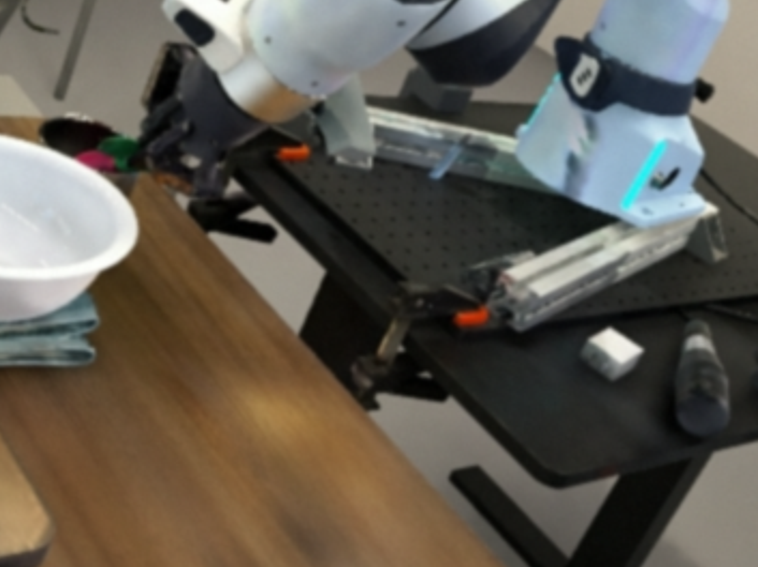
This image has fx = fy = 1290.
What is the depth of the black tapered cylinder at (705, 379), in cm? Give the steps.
Physical size ~ 4.1 cm
Endpoints: (676, 379), (727, 379)
Size in pixels = 727 - 676 = 51 px
Distance from the camera = focal length * physical size / size in pixels = 1290 * 4.1 / 51 = 103.7 cm
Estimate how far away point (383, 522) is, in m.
0.886
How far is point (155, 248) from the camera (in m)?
1.109
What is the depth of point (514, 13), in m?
0.886
